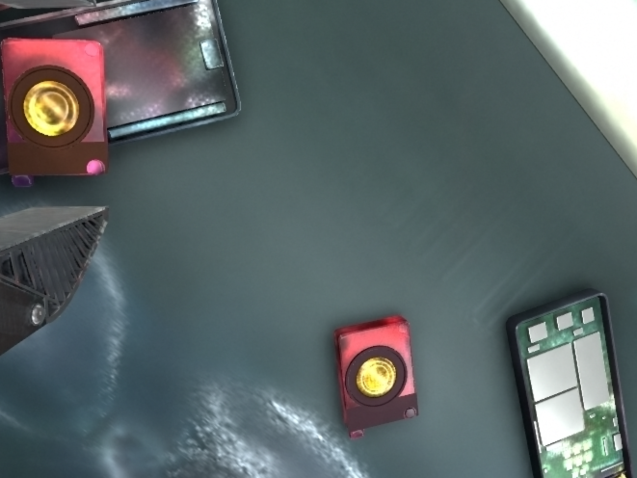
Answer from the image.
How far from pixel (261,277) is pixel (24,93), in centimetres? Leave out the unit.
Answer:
11
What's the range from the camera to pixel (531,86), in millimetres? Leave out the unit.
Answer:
257
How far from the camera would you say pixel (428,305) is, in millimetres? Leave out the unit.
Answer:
266
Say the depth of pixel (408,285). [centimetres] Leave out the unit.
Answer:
26
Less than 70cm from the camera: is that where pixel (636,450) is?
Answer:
Yes.
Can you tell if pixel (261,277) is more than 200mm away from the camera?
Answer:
Yes.
